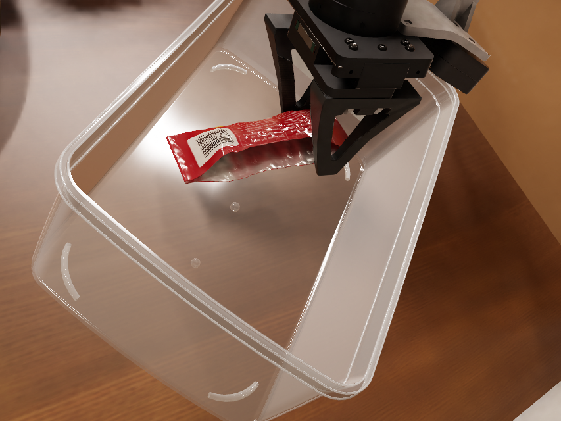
How far does the camera sit from the point at <558, 176> (centimetres)? A rough figure will do. Reply in plain English.
Answer: The point at <558, 176> has a depth from the camera of 71 centimeters.
depth from camera for the point at <465, 366>
Measure in centimetres. A rough figure will do. Reply in plain English.
Answer: In this image, the depth of the point at <465, 366> is roughly 56 centimeters.
Which is more close to camera, the point at <359, 58> or the point at <143, 23>? Reply in plain English.
Answer: Of the point at <359, 58> and the point at <143, 23>, the one in front from the camera's view is the point at <359, 58>.
Can you tell how far the point at <544, 133> is from the camera (centimetres)? A rough figure will do. Reply in plain English.
Answer: The camera is separated from the point at <544, 133> by 71 centimeters.
